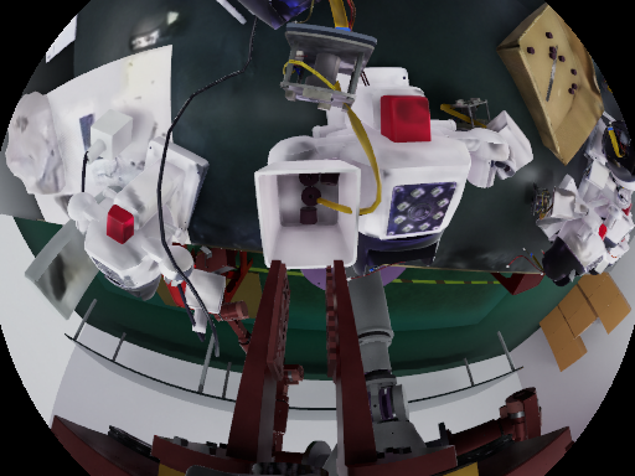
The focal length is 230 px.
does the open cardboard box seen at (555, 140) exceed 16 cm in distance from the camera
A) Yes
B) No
A
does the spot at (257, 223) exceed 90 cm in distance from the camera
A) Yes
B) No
B
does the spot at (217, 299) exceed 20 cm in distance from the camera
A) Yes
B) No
A
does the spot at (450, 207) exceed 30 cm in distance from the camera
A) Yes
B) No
B
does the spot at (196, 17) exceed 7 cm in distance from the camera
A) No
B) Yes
B
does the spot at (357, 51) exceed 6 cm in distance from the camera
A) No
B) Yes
B
